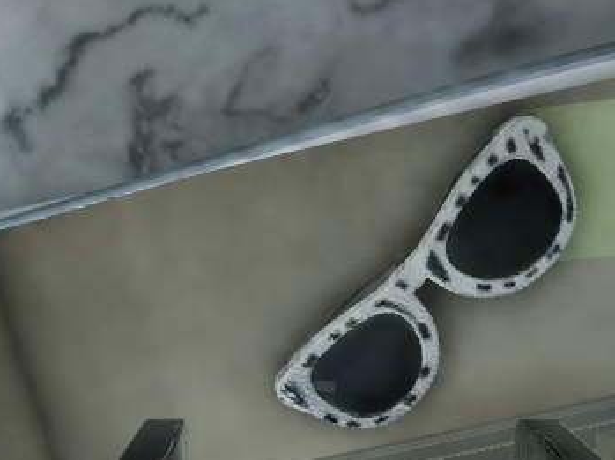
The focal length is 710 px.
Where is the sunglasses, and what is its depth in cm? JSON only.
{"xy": [497, 185], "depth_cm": 21.9}
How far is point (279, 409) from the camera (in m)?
0.255
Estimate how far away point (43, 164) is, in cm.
23.9
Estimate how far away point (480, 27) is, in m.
0.230
